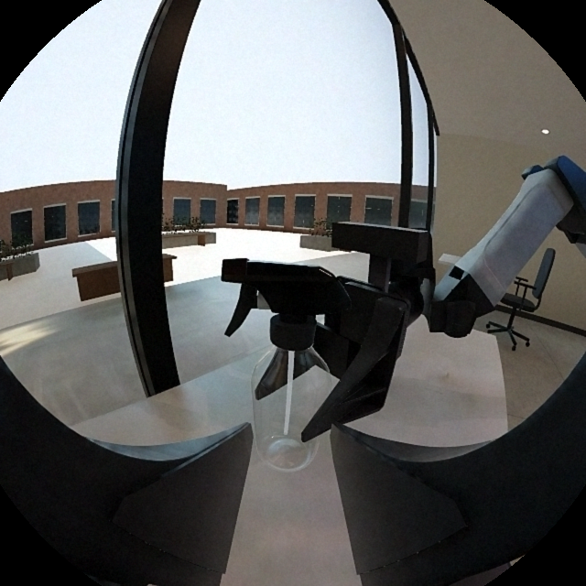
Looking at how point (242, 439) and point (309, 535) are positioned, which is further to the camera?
point (309, 535)

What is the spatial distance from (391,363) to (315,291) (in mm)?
85

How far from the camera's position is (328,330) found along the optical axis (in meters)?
0.227

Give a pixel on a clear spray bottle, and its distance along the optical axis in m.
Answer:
(284, 389), 0.150 m

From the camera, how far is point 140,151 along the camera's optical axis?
213 millimetres

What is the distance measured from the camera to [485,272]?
197 mm

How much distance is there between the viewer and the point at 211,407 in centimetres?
26.1

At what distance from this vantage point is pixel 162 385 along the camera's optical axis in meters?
0.311

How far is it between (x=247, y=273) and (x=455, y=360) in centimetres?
43.0

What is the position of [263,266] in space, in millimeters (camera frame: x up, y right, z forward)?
(16, -19, 149)

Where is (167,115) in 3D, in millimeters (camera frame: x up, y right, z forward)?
(226, -161, 220)

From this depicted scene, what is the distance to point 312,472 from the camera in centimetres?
18.4

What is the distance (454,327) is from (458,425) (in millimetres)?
138

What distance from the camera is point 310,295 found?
15.2 cm

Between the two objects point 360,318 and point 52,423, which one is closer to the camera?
point 52,423

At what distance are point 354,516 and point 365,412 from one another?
0.453 ft

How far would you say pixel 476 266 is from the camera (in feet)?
0.664

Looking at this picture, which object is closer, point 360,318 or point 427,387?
point 360,318
